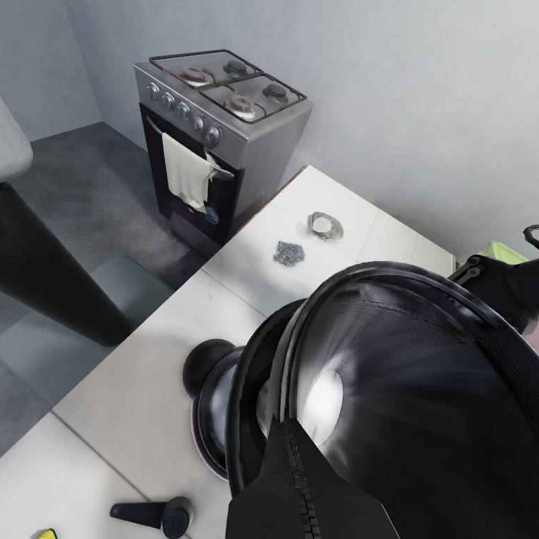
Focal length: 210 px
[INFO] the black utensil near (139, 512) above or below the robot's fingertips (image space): Below.
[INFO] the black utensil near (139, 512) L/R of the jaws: Left.
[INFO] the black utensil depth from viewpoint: 26cm.
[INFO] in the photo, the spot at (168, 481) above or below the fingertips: Below.
